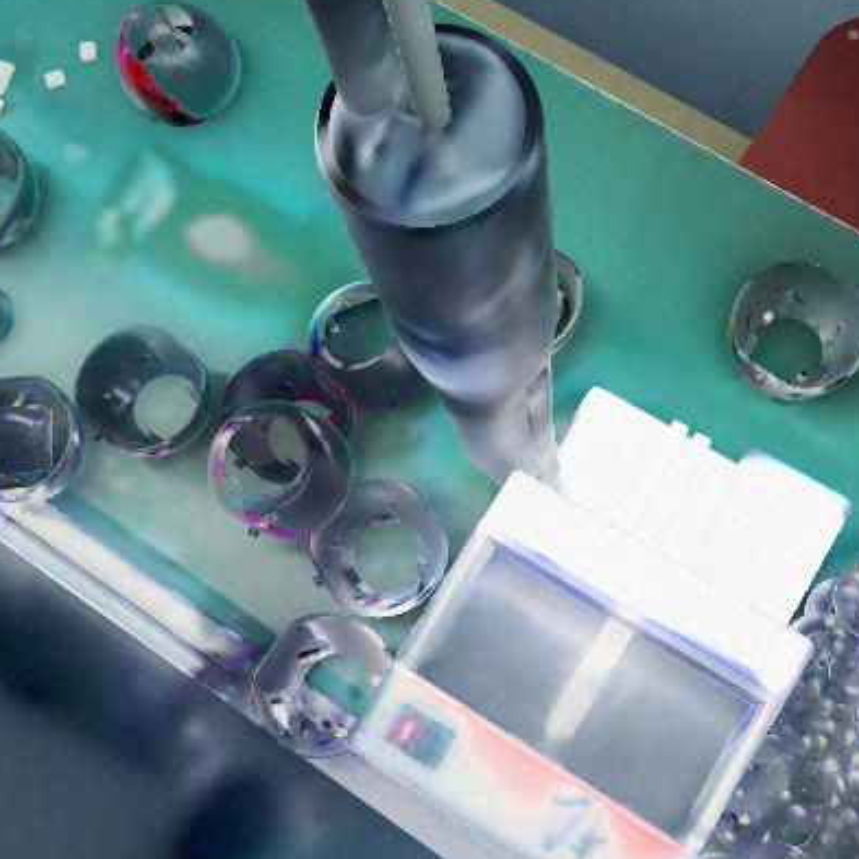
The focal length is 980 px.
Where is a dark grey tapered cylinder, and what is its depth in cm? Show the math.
Location: (446, 114)
Edge pixels: (336, 205), (548, 158)
Apparent size = sqrt((548 - 336)^2 + (205 - 158)^2) = 217 px
True size: about 4.2 cm
Distance = focal length * true size / apparent size = 980 * 4.2 / 217 = 19.0 cm
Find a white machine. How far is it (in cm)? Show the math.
Location: (656, 696)
Edge pixels: (465, 544), (766, 734)
Apparent size = sqrt((766 - 465)^2 + (734 - 544)^2) = 356 px
True size: about 13.0 cm
Distance = focal length * true size / apparent size = 980 * 13.0 / 356 = 35.8 cm
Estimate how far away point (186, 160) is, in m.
0.59
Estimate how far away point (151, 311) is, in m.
0.57
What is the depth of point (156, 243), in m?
0.58
